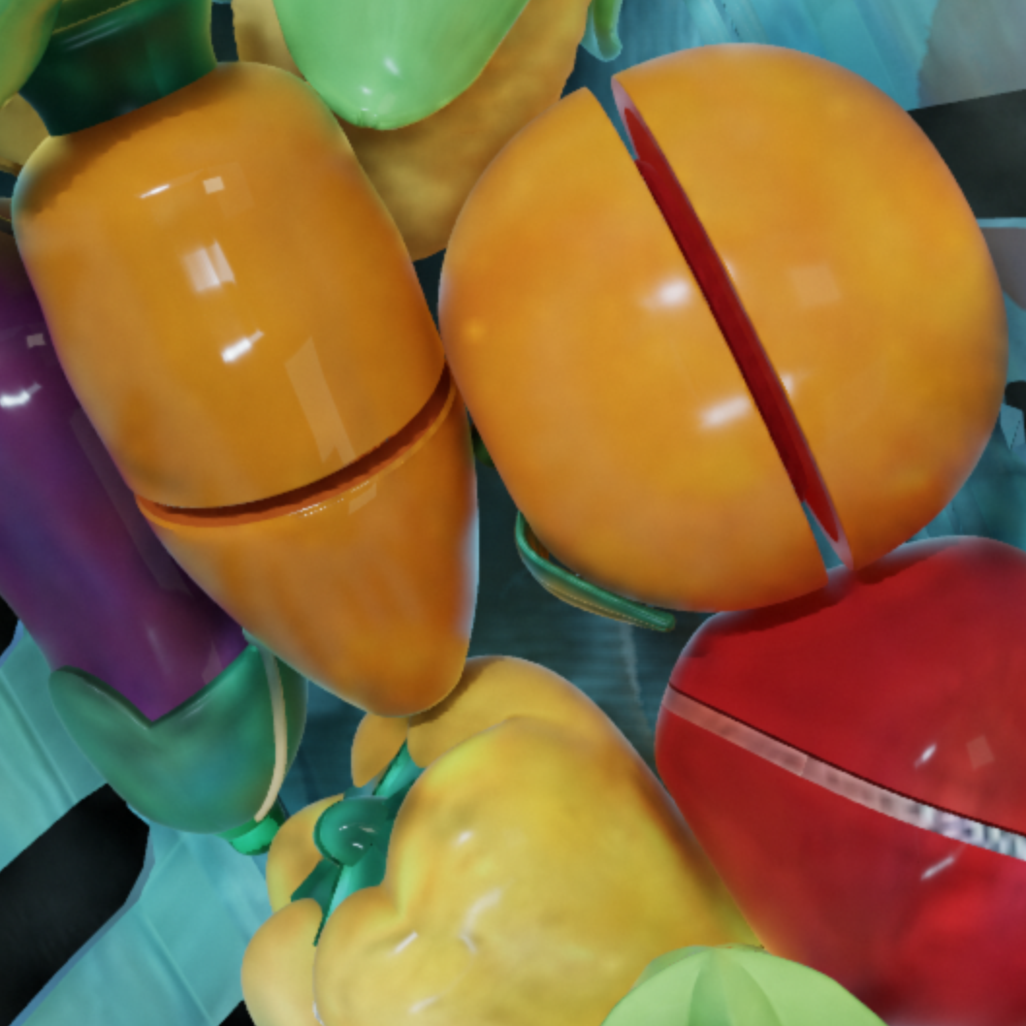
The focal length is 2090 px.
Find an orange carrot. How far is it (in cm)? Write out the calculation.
Position in the image: (216, 237)
Edge pixels: (39, 299), (362, 170)
Apparent span = sqrt((362 - 39)^2 + (299 - 170)^2) = 348 px
True span ≈ 3.2 cm
Depth = focal length * true span / apparent span = 2090 * 3.2 / 348 = 19.2 cm
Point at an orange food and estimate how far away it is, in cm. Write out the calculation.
Position in the image: (840, 317)
Edge pixels: (735, 43), (955, 494)
Apparent span = sqrt((955 - 735)^2 + (494 - 43)^2) = 502 px
True span ≈ 5.0 cm
Depth = focal length * true span / apparent span = 2090 * 5.0 / 502 = 20.8 cm
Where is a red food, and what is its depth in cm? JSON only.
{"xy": [918, 672], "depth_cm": 20.8}
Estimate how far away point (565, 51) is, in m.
0.22
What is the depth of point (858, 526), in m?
0.20
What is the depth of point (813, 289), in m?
0.19
